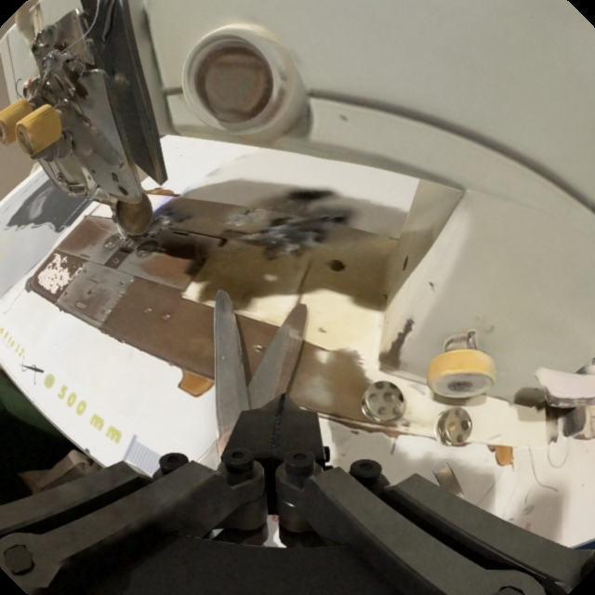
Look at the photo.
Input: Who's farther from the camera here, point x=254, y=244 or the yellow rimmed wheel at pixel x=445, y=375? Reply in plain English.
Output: Point x=254, y=244 is deeper.
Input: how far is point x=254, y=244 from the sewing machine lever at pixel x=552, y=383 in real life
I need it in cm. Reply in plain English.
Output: ~23.5 centimeters
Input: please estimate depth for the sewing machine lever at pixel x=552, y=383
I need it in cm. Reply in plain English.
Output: The camera is 8.2 centimeters from the sewing machine lever at pixel x=552, y=383.
